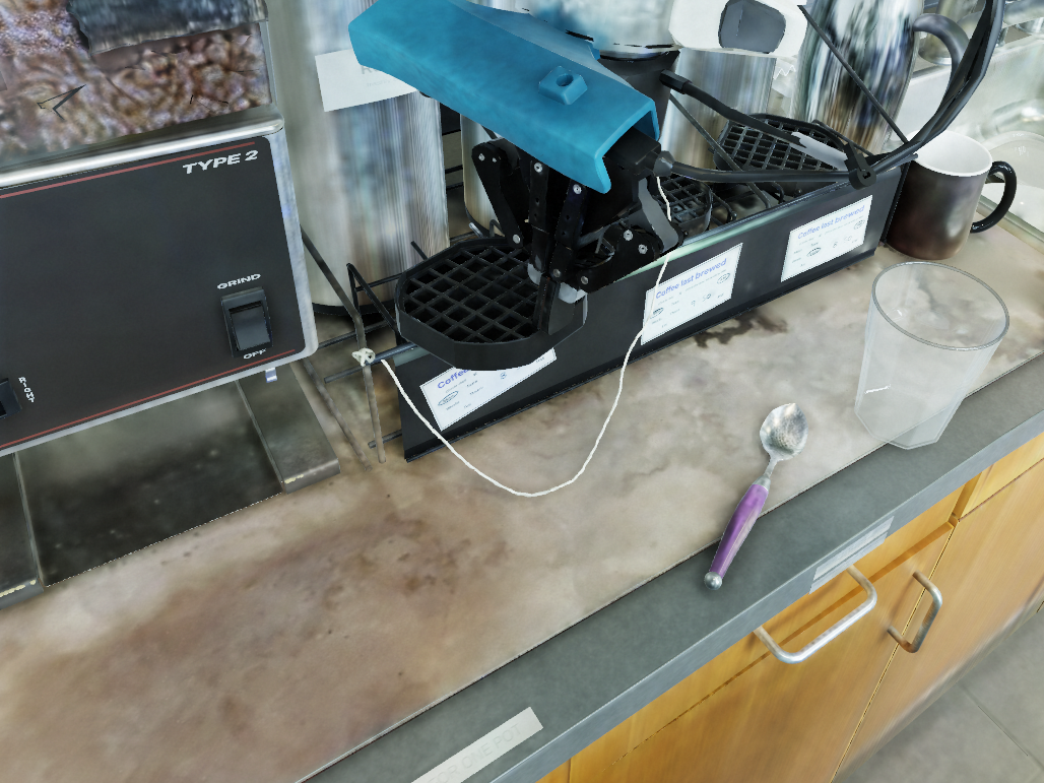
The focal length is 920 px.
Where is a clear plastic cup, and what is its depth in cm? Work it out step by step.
Location: (922, 327)
Endpoints: (865, 428), (962, 270)
Size in the image = √((962 − 865)² + (428 − 270)²) = 185 px
Actual size ≈ 13.6 cm
Depth = focal length × actual size / size in the image = 920 × 13.6 / 185 = 67.6 cm
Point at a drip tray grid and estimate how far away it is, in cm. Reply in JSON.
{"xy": [412, 279], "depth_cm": 55.6}
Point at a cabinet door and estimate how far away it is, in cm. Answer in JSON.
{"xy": [1035, 511], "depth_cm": 101.0}
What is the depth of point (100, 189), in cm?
41.4
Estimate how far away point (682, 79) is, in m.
0.41
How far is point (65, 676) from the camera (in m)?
0.50
